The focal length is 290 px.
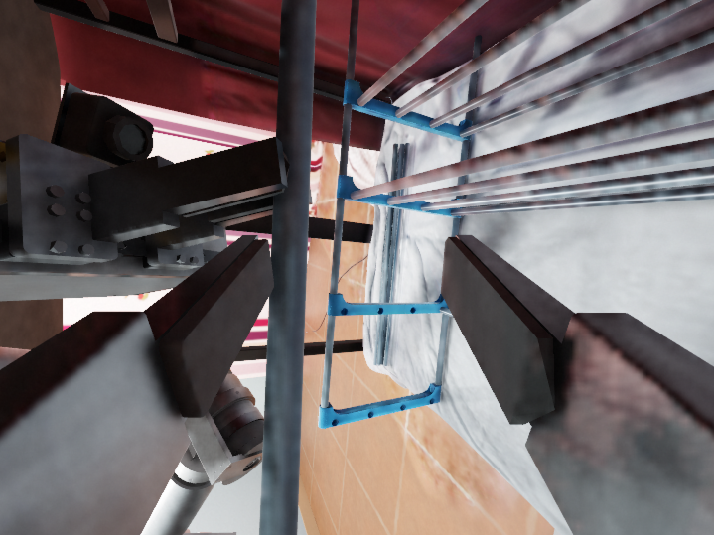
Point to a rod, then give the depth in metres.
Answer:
[295,27], 0.099 metres

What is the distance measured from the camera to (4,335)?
18.37 inches

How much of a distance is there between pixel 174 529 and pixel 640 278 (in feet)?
2.236

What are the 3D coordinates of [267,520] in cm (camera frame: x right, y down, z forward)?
(-2.8, 7.9, 9.2)

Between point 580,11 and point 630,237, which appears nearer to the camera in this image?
point 630,237

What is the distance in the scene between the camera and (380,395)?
1.654 m

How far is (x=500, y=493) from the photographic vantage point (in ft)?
3.185

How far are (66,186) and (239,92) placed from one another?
0.763 meters

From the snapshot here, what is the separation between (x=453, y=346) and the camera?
1.891ft

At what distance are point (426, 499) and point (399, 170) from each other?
138.1 cm

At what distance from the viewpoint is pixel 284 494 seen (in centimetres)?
9.3

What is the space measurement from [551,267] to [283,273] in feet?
1.436

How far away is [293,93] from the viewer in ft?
0.321

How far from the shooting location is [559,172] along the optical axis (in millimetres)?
248

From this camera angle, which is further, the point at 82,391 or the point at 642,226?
the point at 642,226

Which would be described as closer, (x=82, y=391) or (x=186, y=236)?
(x=82, y=391)

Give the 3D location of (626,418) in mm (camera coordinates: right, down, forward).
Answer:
(26, 14, 29)

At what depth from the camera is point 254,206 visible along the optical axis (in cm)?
11.3
